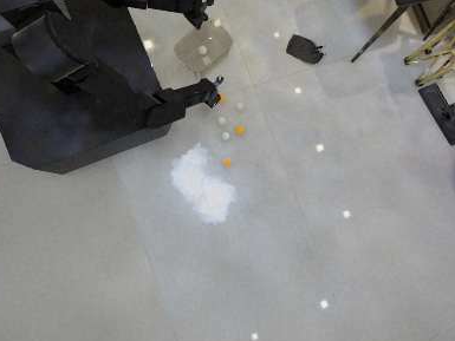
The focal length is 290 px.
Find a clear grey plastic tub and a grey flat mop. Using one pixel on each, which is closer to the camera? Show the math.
Clear grey plastic tub: at (186, 53), depth ≈ 143.6 cm
Grey flat mop: at (431, 92), depth ≈ 159.3 cm
Depths: 143.6 < 159.3
Closer to the camera: clear grey plastic tub
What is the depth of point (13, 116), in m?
1.089
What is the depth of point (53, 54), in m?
0.631
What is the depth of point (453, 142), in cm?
157.6
